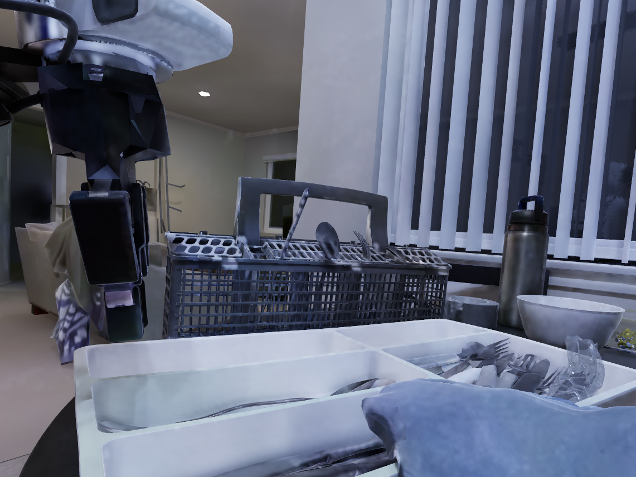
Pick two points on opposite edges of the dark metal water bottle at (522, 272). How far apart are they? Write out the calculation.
Real size ≈ 27.9 cm
Edges: (516, 328), (531, 195)
Size in pixels = √((531 - 516)² + (328 - 195)²) = 134 px
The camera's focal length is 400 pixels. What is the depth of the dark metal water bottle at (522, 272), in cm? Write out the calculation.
Distance = focal length · real size / size in pixels = 400 · 27.9 / 134 = 83.3 cm
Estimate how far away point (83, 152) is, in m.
0.239
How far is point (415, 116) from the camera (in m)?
1.308
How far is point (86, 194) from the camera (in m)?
0.218
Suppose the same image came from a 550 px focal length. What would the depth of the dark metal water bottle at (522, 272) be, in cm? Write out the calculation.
Distance = focal length · real size / size in pixels = 550 · 27.9 / 134 = 114.5 cm
